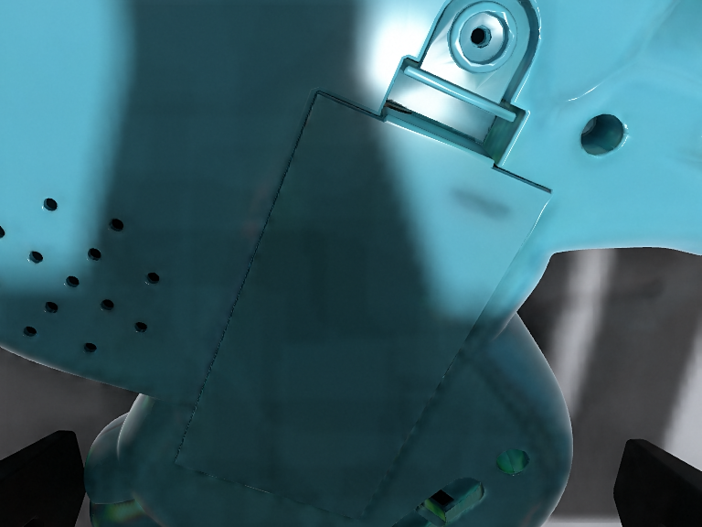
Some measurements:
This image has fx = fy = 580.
Vertically, in the tool's frame, how far is it from the tool tip's line to the point at (x=685, y=323) in mm?
up 23

Need to align with the point at (x=58, y=403): what's my horizontal and vertical correction in mm?
left 58 and up 4

Along the direction of approach, how far does the point at (x=585, y=434) lie ahead of the tips in mm? Leave out the unit.
12

If the gripper were to line up with the point at (x=685, y=323), would it shift left or right?
right

lateral delta fingertips to the point at (x=585, y=434)
Measure in mm.
right 49

How far ahead of the fingertips, along the gripper's axis, is the point at (x=685, y=323) in mm? Leave out the unit.
12

